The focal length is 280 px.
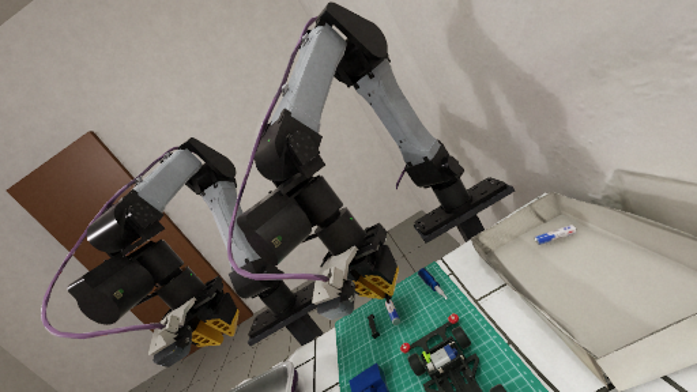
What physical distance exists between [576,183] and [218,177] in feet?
2.309

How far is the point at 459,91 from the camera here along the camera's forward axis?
26.48 inches

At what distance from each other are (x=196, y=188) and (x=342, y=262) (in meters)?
0.455

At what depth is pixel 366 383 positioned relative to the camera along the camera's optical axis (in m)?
0.350

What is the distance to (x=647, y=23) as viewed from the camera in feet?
0.881

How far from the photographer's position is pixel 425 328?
39.3cm

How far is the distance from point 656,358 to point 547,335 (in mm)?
88

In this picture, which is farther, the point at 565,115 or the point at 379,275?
the point at 565,115

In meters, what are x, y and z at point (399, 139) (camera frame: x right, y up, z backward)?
(0.098, 0.108, -0.530)

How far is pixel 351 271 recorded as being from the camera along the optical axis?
38.3 centimetres

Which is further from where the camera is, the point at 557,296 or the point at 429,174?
the point at 429,174

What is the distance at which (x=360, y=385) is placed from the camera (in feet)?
1.155

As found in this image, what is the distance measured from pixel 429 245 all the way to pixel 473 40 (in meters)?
1.626

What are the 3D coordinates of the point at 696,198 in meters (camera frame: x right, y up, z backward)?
(0.402, -0.002, -0.320)

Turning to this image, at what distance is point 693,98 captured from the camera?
270mm

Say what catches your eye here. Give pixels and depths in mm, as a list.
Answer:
- black toy car chassis [444, 357]: 319 mm
- open grey cardboard box [635, 287]: 288 mm
- blue screwdriver [436, 286]: 435 mm

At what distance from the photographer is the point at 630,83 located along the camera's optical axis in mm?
313

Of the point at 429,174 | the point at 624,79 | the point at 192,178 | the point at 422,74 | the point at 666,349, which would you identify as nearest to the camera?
the point at 666,349
